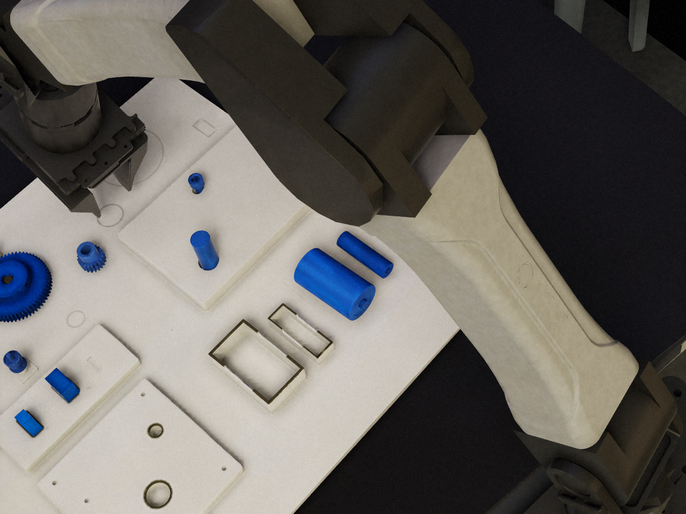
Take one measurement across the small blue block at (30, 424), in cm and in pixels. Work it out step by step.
Actual size ≈ 2.2 cm
Opposite edges: (18, 412), (38, 432)
Size in pixels = √((38 − 18)² + (432 − 412)²) = 28 px
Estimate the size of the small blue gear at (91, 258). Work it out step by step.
Actual size ≈ 2.7 cm
Opposite edges: (81, 243), (99, 270)
Size in pixels = √((99 − 81)² + (270 − 243)²) = 32 px
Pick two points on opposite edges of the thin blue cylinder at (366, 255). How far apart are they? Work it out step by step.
Actual size ≈ 5.2 cm
Opposite edges: (339, 236), (390, 272)
Size in pixels = √((390 − 339)² + (272 − 236)²) = 62 px
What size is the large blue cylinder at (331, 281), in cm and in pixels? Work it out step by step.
Actual size ≈ 6.5 cm
Opposite edges: (300, 260), (368, 307)
Size in pixels = √((368 − 300)² + (307 − 260)²) = 83 px
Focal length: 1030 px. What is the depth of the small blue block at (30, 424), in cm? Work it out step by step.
Depth = focal length × actual size / size in pixels = 1030 × 2.2 / 28 = 80.9 cm
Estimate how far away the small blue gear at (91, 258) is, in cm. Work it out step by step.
Depth = focal length × actual size / size in pixels = 1030 × 2.7 / 32 = 86.9 cm
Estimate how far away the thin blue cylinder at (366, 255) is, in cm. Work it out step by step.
Depth = focal length × actual size / size in pixels = 1030 × 5.2 / 62 = 86.4 cm
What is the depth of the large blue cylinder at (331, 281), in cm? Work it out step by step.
Depth = focal length × actual size / size in pixels = 1030 × 6.5 / 83 = 80.7 cm
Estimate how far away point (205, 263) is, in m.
0.823
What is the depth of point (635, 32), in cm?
193.1
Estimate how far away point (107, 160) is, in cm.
77.8
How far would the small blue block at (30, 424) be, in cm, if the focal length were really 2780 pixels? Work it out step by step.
Depth = focal length × actual size / size in pixels = 2780 × 2.2 / 28 = 218.4 cm
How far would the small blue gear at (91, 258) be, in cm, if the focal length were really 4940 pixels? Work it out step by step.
Depth = focal length × actual size / size in pixels = 4940 × 2.7 / 32 = 416.8 cm
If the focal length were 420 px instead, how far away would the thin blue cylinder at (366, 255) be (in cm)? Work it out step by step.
Depth = focal length × actual size / size in pixels = 420 × 5.2 / 62 = 35.2 cm
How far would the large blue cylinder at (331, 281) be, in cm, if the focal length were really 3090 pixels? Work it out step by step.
Depth = focal length × actual size / size in pixels = 3090 × 6.5 / 83 = 242.0 cm
